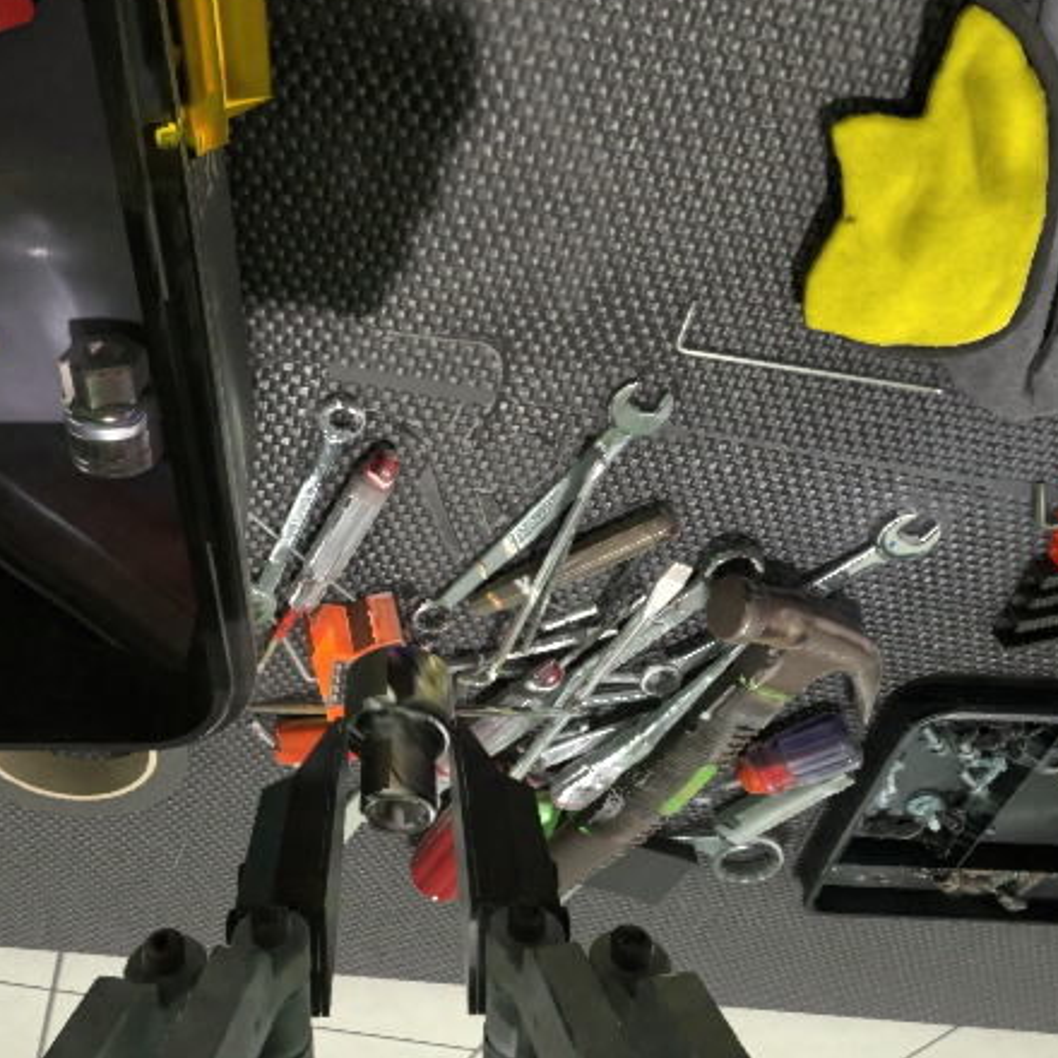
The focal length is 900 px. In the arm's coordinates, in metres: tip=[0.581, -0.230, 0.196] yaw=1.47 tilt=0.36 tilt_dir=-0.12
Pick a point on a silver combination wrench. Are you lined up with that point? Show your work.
Silver combination wrench: at (270, 580)
Going straight down, the gripper lands at: (400, 358)
Error right in the image ≈ -0.052 m
Error up in the image ≈ -0.097 m
Image right, in the arm's axes = (cos(yaw), sin(yaw)) = (cos(1.47), sin(1.47)) = (0.101, 0.995)
Image up, in the arm's axes = (-sin(yaw), cos(yaw)) = (-0.995, 0.101)
Move = error right * image right + error up * image up = -0.052 * (0.101, 0.995) + (-0.097) * (-0.995, 0.101) = (0.091, -0.062) m
Goal = tip + move = (0.581, -0.230) + (0.091, -0.062) = (0.672, -0.292) m
Length of the move = sqrt(0.091^2 + (-0.062)^2) = 0.110 m
Lined up (within 0.02 m)? 0.110 >= 0.02, so no
